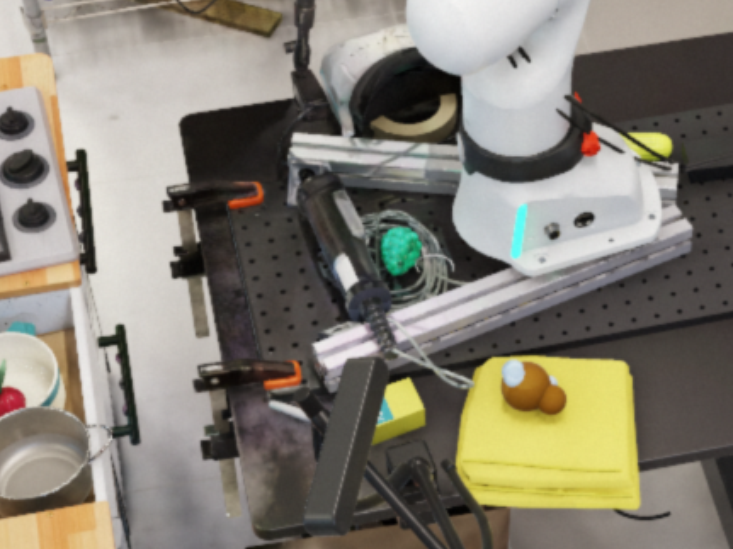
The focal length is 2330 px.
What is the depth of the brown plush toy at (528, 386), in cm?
240.5
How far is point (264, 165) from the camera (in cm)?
263.3
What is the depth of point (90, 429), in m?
2.59
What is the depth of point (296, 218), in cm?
256.7
